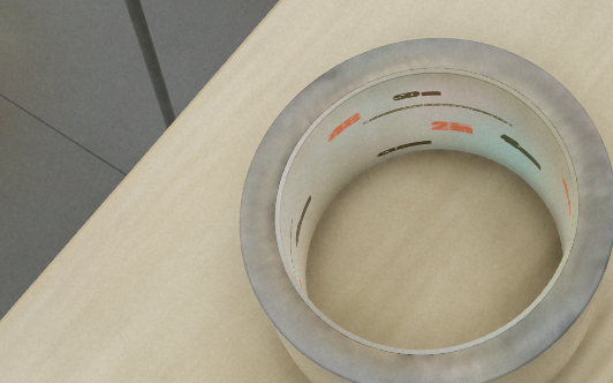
Operator: What's the distance from my viewpoint to the grey tape roll at (x=395, y=115)? Answer in centimetres. No need to be exact.
Robot: Somewhere near 33 cm.
Operator: Which is closer to the camera if you compare the spot at (x=461, y=20) and the spot at (x=416, y=45)?
Robot: The spot at (x=416, y=45) is closest.
Operator: Which is closer to the camera if you compare the spot at (x=163, y=110) and the spot at (x=504, y=338)?
Robot: Going with the spot at (x=504, y=338).
Operator: From where the camera sits, does the spot at (x=303, y=331) lie nearer than the spot at (x=220, y=210)? Return a boolean.
Robot: true
Operator: Give me the direct distance from the spot at (x=504, y=338) to the grey tape roll at (x=395, y=115). Answer in centimetres. No need to be exact.
Robot: Around 8 cm, point to point.
Operator: So how far away from us is the spot at (x=549, y=178) in this picture? Answer in centimetres. No need to be exact.
Robot: The spot at (x=549, y=178) sits about 33 cm away.
Operator: How far is the spot at (x=416, y=45) to the spot at (x=461, y=20)? Answer in centimetres. No need to be exact.
Robot: Best guess: 6 cm.
